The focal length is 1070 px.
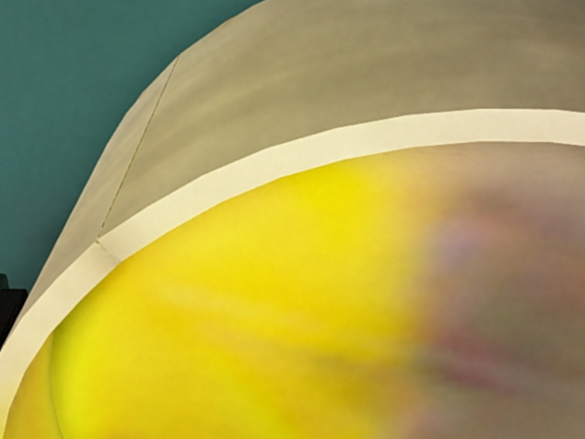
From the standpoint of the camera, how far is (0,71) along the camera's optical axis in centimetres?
11.5

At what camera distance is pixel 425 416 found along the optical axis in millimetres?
91

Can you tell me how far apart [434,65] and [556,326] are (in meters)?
0.029

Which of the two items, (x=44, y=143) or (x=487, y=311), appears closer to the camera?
(x=487, y=311)

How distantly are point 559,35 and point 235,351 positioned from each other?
0.036 m

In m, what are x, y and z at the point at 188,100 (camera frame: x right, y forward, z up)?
(-0.007, 0.076, 0.008)

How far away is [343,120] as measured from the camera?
0.199ft

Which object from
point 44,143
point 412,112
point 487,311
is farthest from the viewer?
point 44,143

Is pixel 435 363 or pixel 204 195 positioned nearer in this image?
pixel 204 195

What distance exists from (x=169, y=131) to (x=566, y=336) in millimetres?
36

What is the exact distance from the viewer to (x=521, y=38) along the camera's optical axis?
68 mm

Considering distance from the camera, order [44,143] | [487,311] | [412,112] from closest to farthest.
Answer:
[412,112], [487,311], [44,143]

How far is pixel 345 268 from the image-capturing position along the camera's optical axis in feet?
0.266

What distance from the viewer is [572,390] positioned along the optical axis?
8.9cm

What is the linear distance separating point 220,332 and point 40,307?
2.0 centimetres

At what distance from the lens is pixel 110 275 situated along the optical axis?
0.269 feet

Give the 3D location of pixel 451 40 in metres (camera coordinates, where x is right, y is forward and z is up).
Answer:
(0.010, 0.068, 0.011)

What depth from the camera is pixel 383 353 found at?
86mm

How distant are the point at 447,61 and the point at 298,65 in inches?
0.40

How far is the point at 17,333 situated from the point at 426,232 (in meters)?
0.030

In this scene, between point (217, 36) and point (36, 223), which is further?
point (36, 223)

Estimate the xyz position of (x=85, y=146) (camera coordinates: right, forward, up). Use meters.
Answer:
(-0.023, 0.120, 0.008)

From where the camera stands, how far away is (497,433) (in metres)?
0.092
